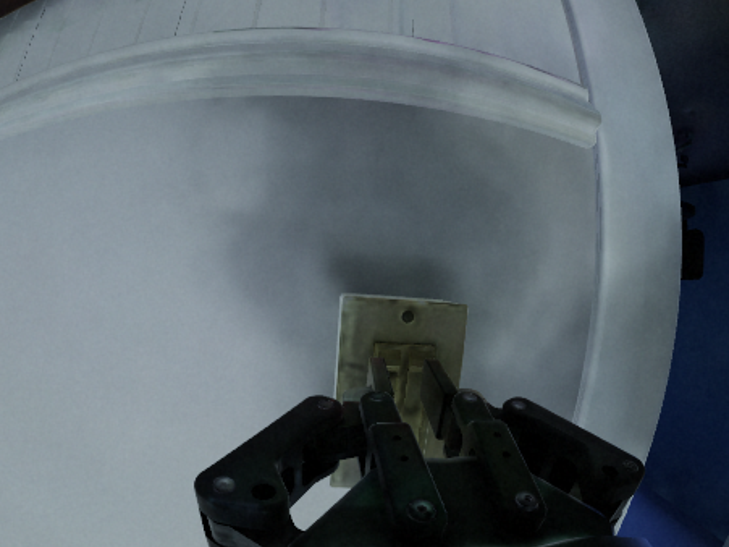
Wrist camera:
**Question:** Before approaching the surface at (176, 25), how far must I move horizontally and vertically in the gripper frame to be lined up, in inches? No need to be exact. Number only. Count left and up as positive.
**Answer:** (+6, +9)

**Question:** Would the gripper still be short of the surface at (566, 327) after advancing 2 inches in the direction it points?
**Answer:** Yes.

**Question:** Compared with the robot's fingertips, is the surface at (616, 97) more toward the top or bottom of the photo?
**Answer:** Top.

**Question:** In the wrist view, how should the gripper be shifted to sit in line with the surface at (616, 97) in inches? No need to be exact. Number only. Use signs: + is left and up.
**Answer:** (-8, +8)

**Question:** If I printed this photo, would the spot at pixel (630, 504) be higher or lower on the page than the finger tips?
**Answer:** Lower.

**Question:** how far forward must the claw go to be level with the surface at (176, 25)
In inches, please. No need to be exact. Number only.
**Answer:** 4

